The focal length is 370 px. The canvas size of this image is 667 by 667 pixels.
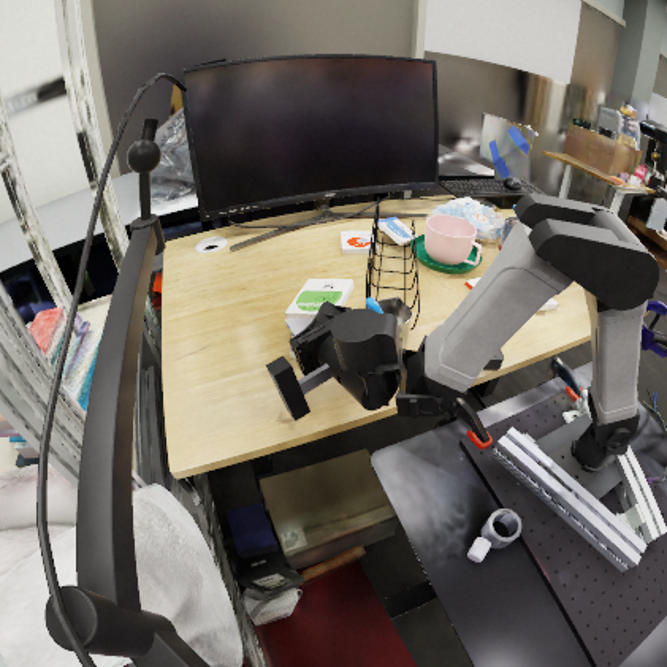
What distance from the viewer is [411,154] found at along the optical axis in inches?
40.76

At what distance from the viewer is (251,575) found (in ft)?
2.96

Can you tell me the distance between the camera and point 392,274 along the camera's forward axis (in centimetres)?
84.3

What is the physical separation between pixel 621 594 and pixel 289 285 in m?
0.85

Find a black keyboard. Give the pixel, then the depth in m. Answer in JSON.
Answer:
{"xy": [496, 192], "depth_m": 1.130}

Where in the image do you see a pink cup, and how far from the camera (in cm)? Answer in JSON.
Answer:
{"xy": [460, 235], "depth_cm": 90.5}

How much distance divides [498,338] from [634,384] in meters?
0.20

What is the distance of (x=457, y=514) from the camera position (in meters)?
0.48

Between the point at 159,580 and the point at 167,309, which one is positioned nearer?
the point at 159,580

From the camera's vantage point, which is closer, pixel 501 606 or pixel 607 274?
pixel 607 274

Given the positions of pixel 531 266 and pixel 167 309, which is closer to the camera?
pixel 531 266

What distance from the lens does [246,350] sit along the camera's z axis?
0.66 metres

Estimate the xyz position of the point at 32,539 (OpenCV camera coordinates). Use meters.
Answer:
(-0.352, 0.228, 0.283)

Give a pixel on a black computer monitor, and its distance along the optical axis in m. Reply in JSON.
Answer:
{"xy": [255, 152], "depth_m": 0.905}

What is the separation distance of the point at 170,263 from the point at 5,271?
928 millimetres

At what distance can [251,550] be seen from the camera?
916 millimetres

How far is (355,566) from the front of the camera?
100.9cm

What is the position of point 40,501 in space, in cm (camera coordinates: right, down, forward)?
(-11.0, 5.9, 9.8)

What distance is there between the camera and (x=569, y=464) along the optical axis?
1.529 feet

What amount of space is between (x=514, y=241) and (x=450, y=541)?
400mm
